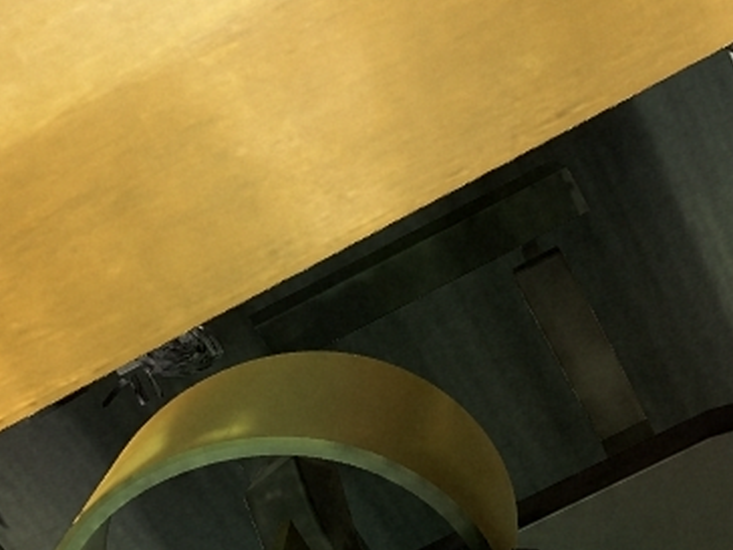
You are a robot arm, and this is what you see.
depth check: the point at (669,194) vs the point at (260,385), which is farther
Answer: The point at (669,194).
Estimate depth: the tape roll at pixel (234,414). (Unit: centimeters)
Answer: Approximately 14.8 cm.
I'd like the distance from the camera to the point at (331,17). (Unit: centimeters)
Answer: Approximately 22.8 cm.
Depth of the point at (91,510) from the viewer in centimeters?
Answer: Approximately 14.7 cm.
